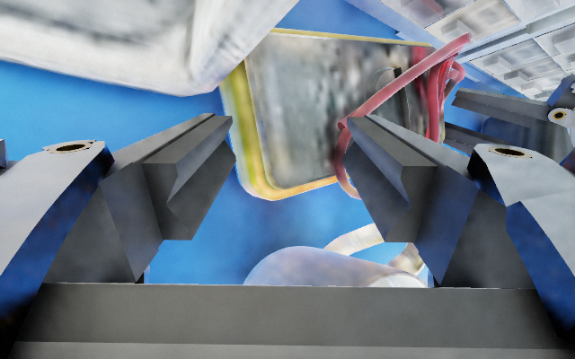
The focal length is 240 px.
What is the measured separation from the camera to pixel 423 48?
17.1cm

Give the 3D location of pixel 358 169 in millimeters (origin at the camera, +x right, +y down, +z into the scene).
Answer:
(27, -4, 88)

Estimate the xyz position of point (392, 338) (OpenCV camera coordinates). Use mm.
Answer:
(8, 12, 17)

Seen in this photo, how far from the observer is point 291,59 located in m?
0.116

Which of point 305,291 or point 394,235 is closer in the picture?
point 305,291

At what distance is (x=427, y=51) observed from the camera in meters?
0.173

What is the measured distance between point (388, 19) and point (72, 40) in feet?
0.744

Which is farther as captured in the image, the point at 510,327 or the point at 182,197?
the point at 182,197

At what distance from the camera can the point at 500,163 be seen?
36 mm

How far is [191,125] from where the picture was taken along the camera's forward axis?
3.15 inches

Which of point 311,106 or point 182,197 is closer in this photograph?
point 182,197

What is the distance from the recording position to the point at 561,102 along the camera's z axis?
0.164m

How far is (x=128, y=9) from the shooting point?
0.349 ft

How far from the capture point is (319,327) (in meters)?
0.018

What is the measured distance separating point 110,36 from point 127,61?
0.44 inches

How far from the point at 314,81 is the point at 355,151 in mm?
49

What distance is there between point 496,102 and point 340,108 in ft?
0.471
